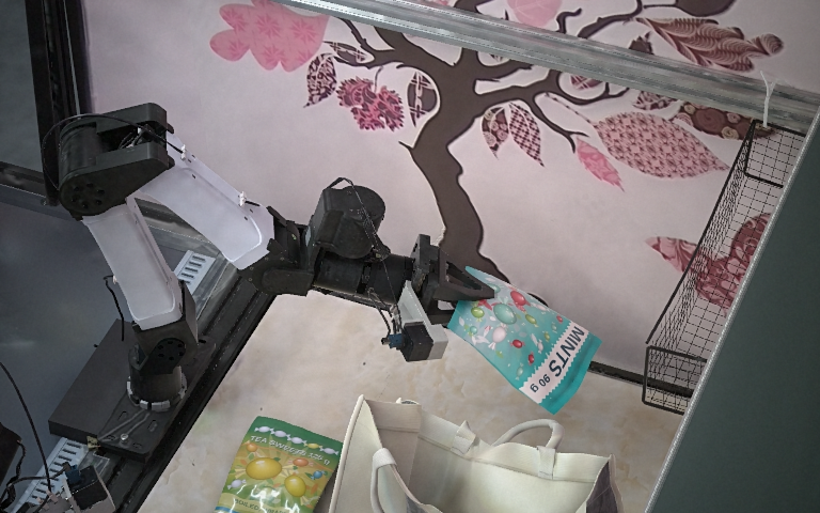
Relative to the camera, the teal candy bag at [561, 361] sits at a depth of 3.05m.
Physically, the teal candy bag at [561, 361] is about 0.17m in length.
